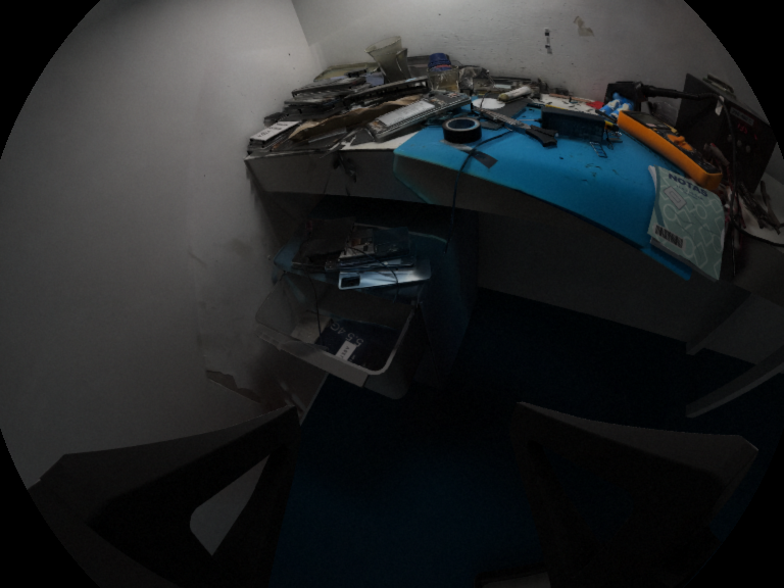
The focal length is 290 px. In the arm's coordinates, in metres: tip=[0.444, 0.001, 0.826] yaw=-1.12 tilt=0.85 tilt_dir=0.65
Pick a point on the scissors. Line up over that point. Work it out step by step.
Scissors: pixel (548, 137)
Spot straight below the gripper: (454, 462)
Error right in the picture ≈ 0.186 m
Error up in the picture ≈ 0.319 m
Picture right, in the arm's axes = (cos(yaw), sin(yaw)) = (cos(-1.12), sin(-1.12)) = (0.436, -0.900)
Picture up, in the arm's axes = (-sin(yaw), cos(yaw)) = (0.900, 0.436)
Move = error right · picture right + error up · picture up = 0.186 · (0.436, -0.900) + 0.319 · (0.900, 0.436) = (0.368, -0.028) m
Target = tip + move = (0.444, 0.001) + (0.368, -0.028) = (0.812, -0.027) m
Distance to move = √(0.368² + (-0.028)²) = 0.369 m
Lined up before the move (within 0.02 m)? 0.369 ≥ 0.02, so no
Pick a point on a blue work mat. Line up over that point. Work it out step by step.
Blue work mat: pixel (576, 178)
Spot straight below the gripper: (454, 462)
Error right in the picture ≈ 0.187 m
Error up in the picture ≈ 0.237 m
Picture right, in the arm's axes = (cos(yaw), sin(yaw)) = (cos(-1.12), sin(-1.12)) = (0.436, -0.900)
Picture up, in the arm's axes = (-sin(yaw), cos(yaw)) = (0.900, 0.436)
Move = error right · picture right + error up · picture up = 0.187 · (0.436, -0.900) + 0.237 · (0.900, 0.436) = (0.295, -0.065) m
Target = tip + move = (0.444, 0.001) + (0.295, -0.065) = (0.739, -0.064) m
Distance to move = √(0.295² + (-0.065)²) = 0.302 m
Lined up before the move (within 0.02 m)? 0.302 ≥ 0.02, so no
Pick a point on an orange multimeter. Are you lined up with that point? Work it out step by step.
Orange multimeter: pixel (688, 166)
Spot straight below the gripper: (454, 462)
Error right in the picture ≈ 0.374 m
Error up in the picture ≈ 0.232 m
Picture right, in the arm's axes = (cos(yaw), sin(yaw)) = (cos(-1.12), sin(-1.12)) = (0.436, -0.900)
Picture up, in the arm's axes = (-sin(yaw), cos(yaw)) = (0.900, 0.436)
Move = error right · picture right + error up · picture up = 0.374 · (0.436, -0.900) + 0.232 · (0.900, 0.436) = (0.372, -0.235) m
Target = tip + move = (0.444, 0.001) + (0.372, -0.235) = (0.816, -0.234) m
Distance to move = √(0.372² + (-0.235)²) = 0.440 m
Lined up (within 0.02 m)? 0.440 ≥ 0.02, so no
